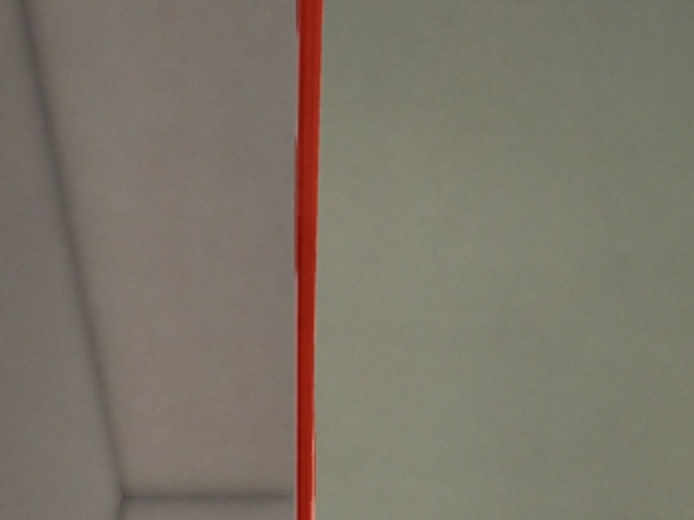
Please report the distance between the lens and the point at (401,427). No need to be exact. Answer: about 1.2 meters
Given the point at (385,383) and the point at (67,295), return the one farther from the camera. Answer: the point at (385,383)
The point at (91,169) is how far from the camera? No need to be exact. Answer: about 0.3 meters
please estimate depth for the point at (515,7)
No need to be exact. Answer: about 1.4 meters
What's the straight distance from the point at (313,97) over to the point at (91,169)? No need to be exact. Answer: about 0.3 meters
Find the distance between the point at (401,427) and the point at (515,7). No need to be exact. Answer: about 0.7 meters
